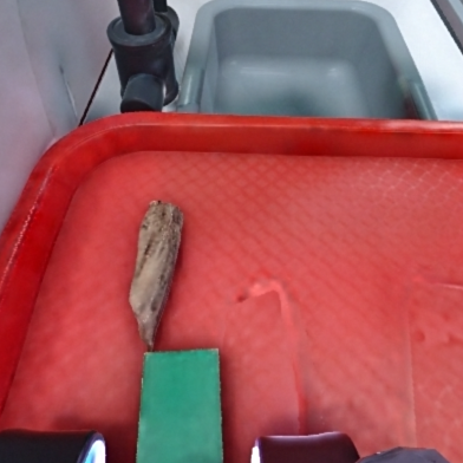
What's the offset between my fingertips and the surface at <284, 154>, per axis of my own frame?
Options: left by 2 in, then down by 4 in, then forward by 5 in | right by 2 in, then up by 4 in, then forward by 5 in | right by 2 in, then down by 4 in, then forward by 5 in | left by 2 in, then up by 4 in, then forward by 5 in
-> right by 2 in, then up by 4 in, then forward by 5 in
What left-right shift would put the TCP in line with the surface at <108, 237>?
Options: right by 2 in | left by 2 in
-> left by 2 in
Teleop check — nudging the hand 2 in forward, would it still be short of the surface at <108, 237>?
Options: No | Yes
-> Yes
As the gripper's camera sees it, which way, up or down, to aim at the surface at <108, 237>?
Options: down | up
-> up
